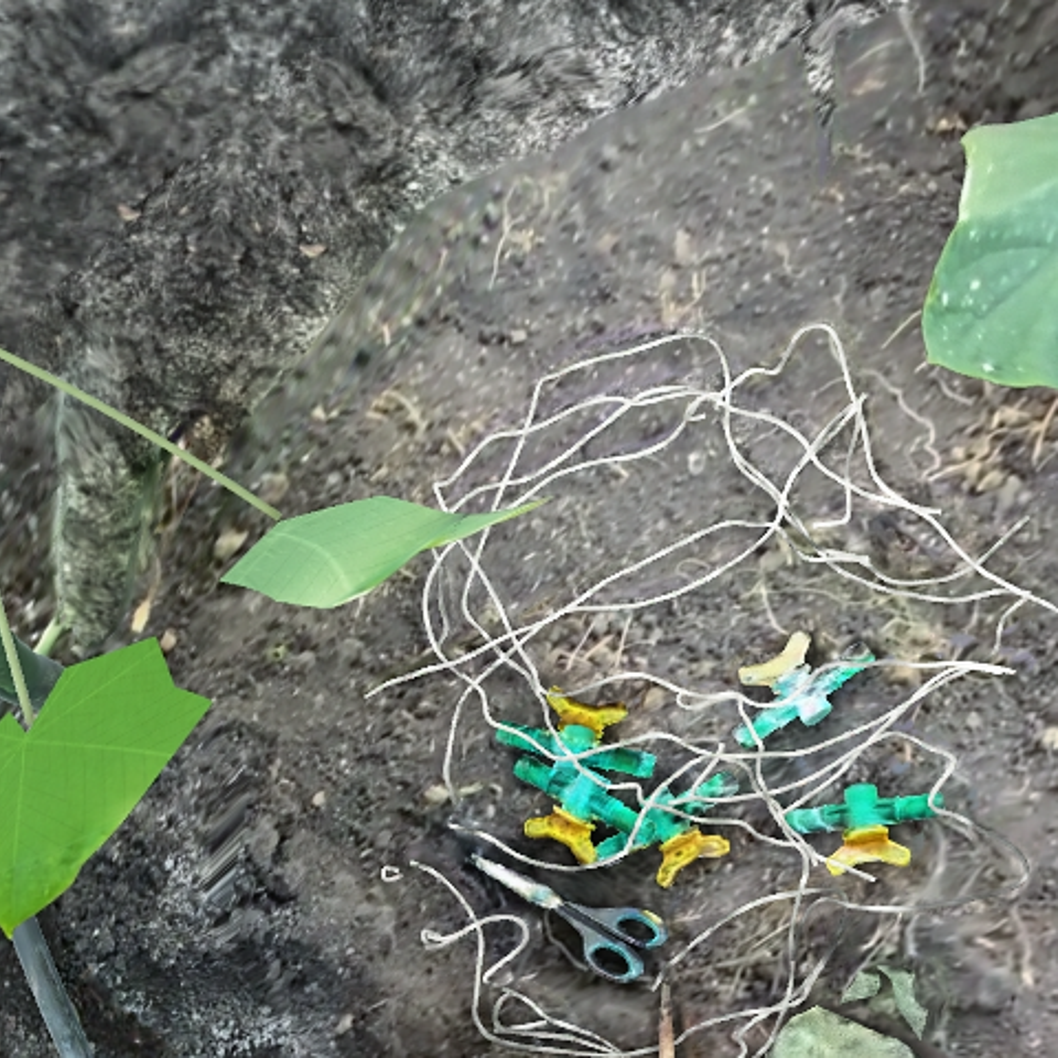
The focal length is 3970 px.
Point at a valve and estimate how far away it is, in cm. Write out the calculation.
Location: (675, 849)
Edge pixels: (657, 881), (680, 815)
Size in the image = √((680 - 657)² + (881 - 815)²) = 70 px
True size ≈ 4.3 cm
Distance from the camera = focal length · true size / size in the image = 3970 · 4.3 / 70 = 243.9 cm
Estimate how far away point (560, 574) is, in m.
2.555
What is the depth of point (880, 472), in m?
2.540
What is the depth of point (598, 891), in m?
2.455
